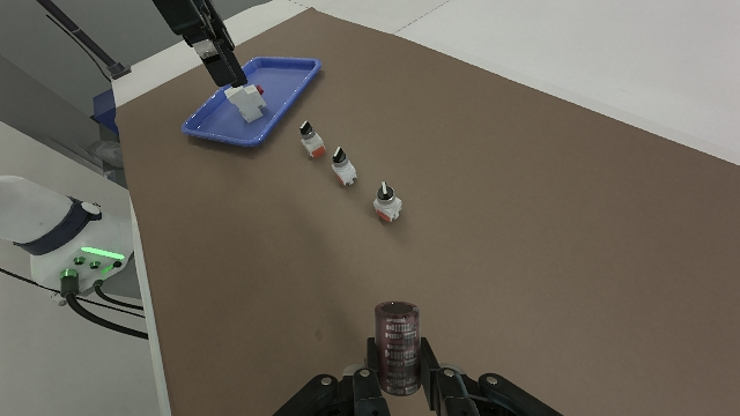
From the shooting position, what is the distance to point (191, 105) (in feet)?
2.245

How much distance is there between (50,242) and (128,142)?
11.75 inches

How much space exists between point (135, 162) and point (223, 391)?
60.6cm

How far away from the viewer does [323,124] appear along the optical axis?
537 mm

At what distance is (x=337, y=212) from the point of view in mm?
407

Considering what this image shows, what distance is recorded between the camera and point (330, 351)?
299mm

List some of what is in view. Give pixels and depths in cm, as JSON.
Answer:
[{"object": "white stepped block", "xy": [249, 109], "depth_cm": 56.2}, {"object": "white switch", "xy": [387, 199], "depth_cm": 33.0}]

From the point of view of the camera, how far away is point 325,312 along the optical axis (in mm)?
324

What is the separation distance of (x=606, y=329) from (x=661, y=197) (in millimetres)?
220

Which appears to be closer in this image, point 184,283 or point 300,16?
point 184,283

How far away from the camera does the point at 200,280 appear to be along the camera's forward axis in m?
0.384

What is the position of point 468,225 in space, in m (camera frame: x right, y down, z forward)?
(0.151, 0.027, 0.354)

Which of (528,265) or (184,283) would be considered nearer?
(528,265)

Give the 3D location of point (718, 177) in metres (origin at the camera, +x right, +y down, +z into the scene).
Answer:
(0.490, -0.043, 0.326)

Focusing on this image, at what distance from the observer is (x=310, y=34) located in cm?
79.7

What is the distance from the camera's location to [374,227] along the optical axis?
379mm

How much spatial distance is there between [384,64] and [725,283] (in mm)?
699

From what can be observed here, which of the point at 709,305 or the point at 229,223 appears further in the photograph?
the point at 229,223
